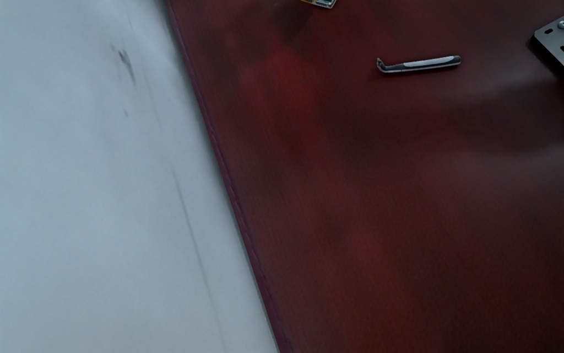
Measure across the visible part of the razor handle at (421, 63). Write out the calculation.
Real size ≈ 11.7 cm
Endpoints: (377, 65), (459, 63)
Size in the image = sqrt((459 - 377)^2 + (65 - 63)^2) = 82 px
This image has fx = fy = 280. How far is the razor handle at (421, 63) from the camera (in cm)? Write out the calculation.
Depth = focal length * real size / size in the image = 280 * 11.7 / 82 = 40.0 cm
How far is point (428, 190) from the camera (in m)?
0.399
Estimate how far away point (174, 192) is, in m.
0.359
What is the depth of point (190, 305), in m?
0.285
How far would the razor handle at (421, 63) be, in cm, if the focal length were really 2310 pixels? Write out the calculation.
Depth = focal length * real size / size in the image = 2310 * 11.7 / 82 = 329.6 cm
